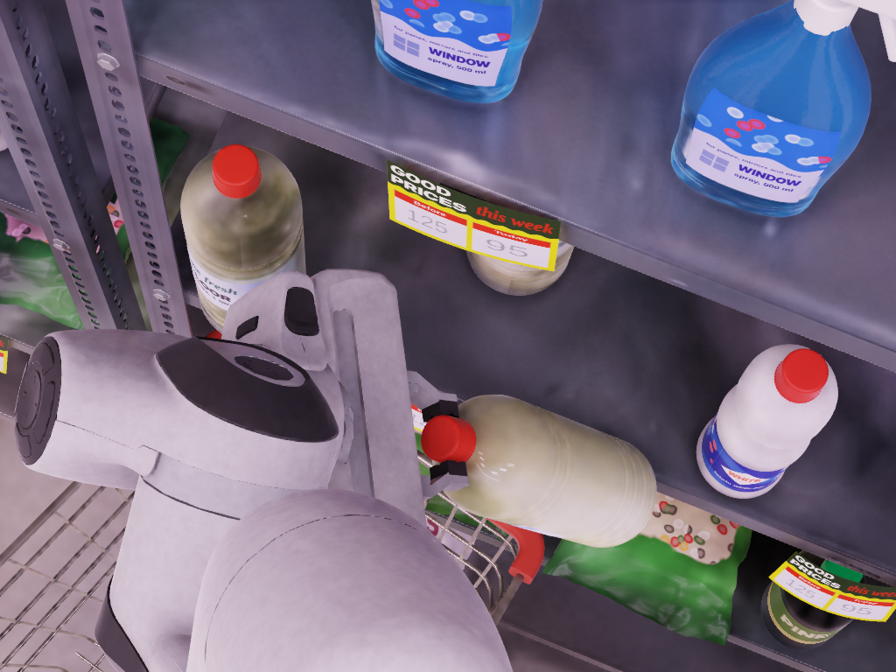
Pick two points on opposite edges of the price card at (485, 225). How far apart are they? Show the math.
Actual size ≈ 10.1 cm
Edges: (388, 191), (557, 251)
Size in the image = √((557 - 388)² + (251 - 191)²) = 179 px
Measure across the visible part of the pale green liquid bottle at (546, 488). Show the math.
Actual size ≈ 7.9 cm
Edges: (534, 531), (567, 418)
Size in the image = √((567 - 534)² + (531 - 418)²) = 118 px
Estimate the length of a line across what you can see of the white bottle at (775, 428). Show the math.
Actual size ≈ 6.5 cm
Edges: (728, 393), (804, 450)
Size in the image = √((804 - 728)² + (450 - 393)²) = 95 px
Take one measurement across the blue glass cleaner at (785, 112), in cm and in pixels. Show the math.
Actual size ≈ 9.0 cm
Edges: (691, 73), (858, 143)
Size in the image = √((858 - 691)² + (143 - 73)²) = 181 px
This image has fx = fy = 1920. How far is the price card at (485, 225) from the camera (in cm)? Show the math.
Distance from the camera = focal length · actual size / size in the image = 1920 · 10.1 / 179 = 108.3 cm
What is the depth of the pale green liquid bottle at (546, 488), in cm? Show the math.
Distance from the camera = focal length · actual size / size in the image = 1920 · 7.9 / 118 = 128.5 cm
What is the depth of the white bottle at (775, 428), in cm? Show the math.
Distance from the camera = focal length · actual size / size in the image = 1920 · 6.5 / 95 = 131.4 cm
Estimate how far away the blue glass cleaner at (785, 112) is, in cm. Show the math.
Distance from the camera = focal length · actual size / size in the image = 1920 · 9.0 / 181 = 95.5 cm
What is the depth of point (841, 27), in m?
0.868
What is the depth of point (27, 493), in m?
2.261
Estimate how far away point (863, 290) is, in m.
1.046
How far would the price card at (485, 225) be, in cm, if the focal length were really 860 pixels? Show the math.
Distance from the camera = focal length · actual size / size in the image = 860 · 10.1 / 179 = 48.5 cm
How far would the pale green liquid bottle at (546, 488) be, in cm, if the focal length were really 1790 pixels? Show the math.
Distance from the camera = focal length · actual size / size in the image = 1790 · 7.9 / 118 = 119.8 cm
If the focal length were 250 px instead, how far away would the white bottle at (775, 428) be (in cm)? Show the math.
Distance from the camera = focal length · actual size / size in the image = 250 · 6.5 / 95 = 17.1 cm
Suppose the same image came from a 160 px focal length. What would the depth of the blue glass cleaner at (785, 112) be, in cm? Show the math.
Distance from the camera = focal length · actual size / size in the image = 160 · 9.0 / 181 = 8.0 cm
